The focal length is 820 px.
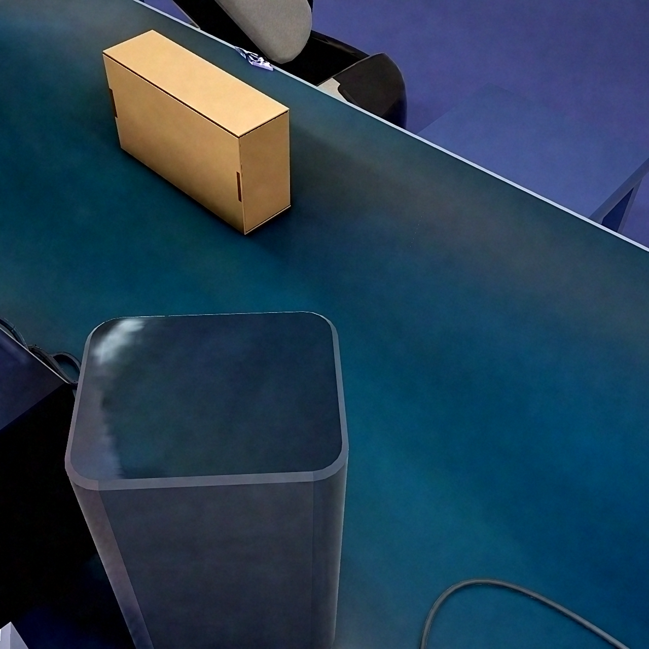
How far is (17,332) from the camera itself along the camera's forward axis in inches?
24.67

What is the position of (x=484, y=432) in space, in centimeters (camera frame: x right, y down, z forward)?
(12.1, 8.1, 61.6)

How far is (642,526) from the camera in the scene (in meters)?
0.565

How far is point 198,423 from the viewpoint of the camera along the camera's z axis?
359 millimetres

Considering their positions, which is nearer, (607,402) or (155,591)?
(155,591)

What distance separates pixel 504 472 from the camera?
0.592 m

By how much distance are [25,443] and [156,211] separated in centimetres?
39.0

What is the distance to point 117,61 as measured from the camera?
2.484ft

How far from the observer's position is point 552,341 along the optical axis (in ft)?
2.226

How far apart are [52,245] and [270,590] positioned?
44.6 centimetres

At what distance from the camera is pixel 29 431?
0.429 m

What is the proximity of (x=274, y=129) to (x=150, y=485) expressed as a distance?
1.440ft

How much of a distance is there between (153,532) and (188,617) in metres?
0.095

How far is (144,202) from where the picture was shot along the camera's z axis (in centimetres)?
79.0

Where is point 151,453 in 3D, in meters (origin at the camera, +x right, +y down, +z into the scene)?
(-0.074, 0.055, 0.348)

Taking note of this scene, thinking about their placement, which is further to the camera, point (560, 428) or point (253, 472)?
point (560, 428)

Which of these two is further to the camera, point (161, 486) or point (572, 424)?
point (572, 424)
